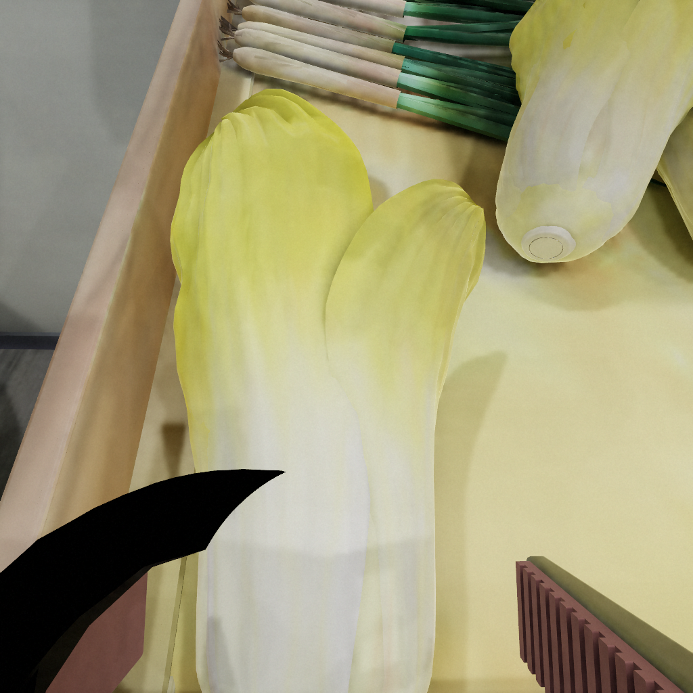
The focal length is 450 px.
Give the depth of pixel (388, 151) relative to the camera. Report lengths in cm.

Roughly 31.5 cm from the viewpoint.

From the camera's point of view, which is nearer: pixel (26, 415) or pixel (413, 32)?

Going with pixel (413, 32).

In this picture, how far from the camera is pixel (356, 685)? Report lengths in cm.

Approximately 11.0 cm.

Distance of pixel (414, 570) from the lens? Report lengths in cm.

12.3 cm.

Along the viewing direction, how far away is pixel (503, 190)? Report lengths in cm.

Approximately 23.6 cm.

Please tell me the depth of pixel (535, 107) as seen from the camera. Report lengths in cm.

23.2 cm.

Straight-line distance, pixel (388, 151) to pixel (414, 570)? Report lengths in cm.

Around 27.6 cm.

